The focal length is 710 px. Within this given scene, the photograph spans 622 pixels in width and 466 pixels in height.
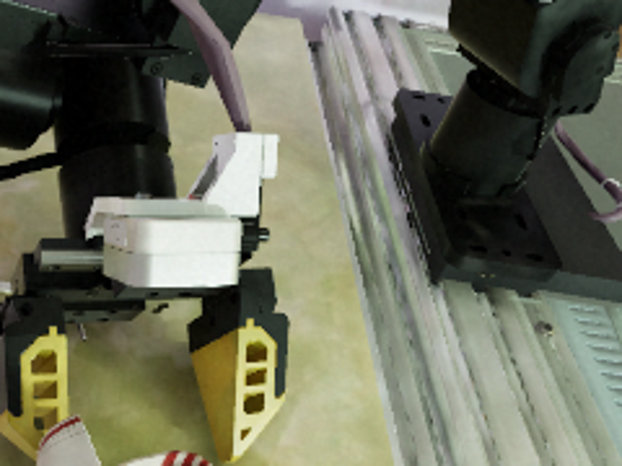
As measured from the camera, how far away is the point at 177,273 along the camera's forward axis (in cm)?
23.7

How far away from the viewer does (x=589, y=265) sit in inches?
20.39

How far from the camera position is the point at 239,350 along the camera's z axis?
0.312 meters

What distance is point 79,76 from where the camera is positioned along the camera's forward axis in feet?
1.066

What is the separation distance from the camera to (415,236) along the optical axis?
0.540 meters

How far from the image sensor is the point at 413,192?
562 mm
